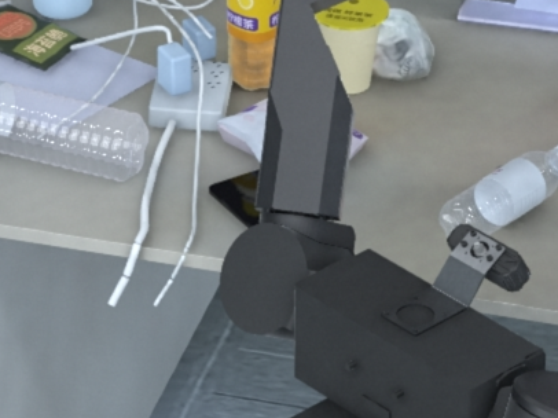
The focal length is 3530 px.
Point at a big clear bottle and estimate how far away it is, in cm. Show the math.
Pixel: (44, 131)
Edge pixels: (42, 163), (59, 95)
Span in pixels = sqrt((59 - 42)^2 + (163 - 95)^2) = 70 px
Physical span: about 8.2 cm
Distance from the camera = focal length * physical span / span in pixels = 3530 * 8.2 / 70 = 413.5 cm
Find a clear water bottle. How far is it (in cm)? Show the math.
Pixel: (513, 190)
Edge pixels: (492, 172), (519, 216)
Span in pixels = sqrt((519 - 492)^2 + (216 - 172)^2) = 52 px
Physical span: about 5.8 cm
Distance from the camera = focal length * physical span / span in pixels = 3530 * 5.8 / 52 = 393.7 cm
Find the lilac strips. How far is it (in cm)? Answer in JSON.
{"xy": [532, 17], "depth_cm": 440.3}
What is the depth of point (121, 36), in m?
4.267
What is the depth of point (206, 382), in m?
5.068
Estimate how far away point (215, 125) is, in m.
4.192
